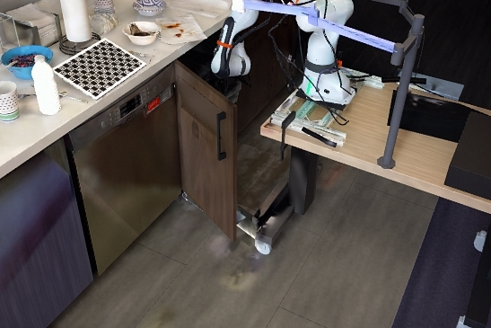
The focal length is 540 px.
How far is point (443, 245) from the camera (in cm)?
265.2
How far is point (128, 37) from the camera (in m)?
2.24
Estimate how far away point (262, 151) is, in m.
3.15
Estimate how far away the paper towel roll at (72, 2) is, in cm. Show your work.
Physical size: about 9.5 cm
Opposite edges: (61, 4), (86, 0)
Size in pixels = sqrt((86 - 61)^2 + (4 - 0)^2) = 25 px
Distance from the camera = focal length * physical size / size in pixels = 540 * 9.5 / 25 = 205.2 cm
